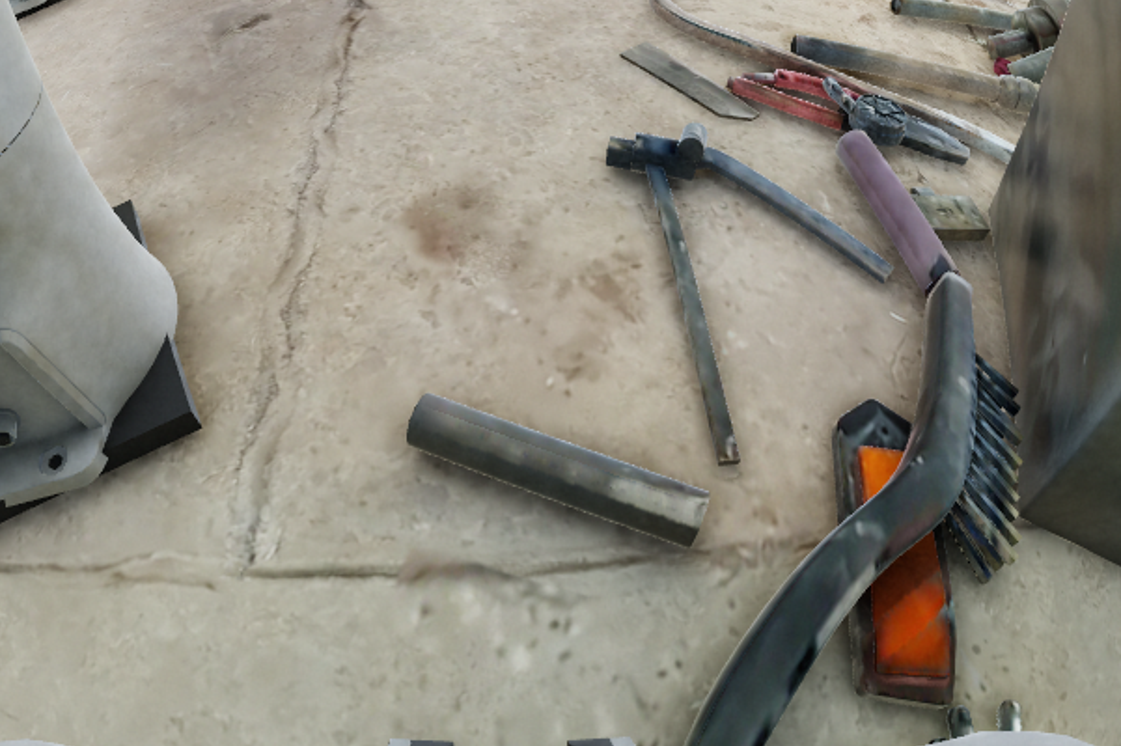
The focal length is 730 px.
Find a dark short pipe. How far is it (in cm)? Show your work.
Pixel: (610, 497)
Opposite edges: (410, 418), (702, 521)
Apparent size = √((702 − 410)² + (521 − 418)²) = 310 px
Physical size ≈ 12.7 cm
Depth = focal length × physical size / apparent size = 730 × 12.7 / 310 = 29.9 cm
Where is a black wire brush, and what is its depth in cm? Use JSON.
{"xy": [784, 655], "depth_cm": 23.6}
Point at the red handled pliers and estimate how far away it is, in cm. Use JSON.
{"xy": [804, 110], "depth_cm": 46.0}
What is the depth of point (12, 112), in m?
0.219
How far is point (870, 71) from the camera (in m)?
0.498
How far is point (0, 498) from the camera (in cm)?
28.5
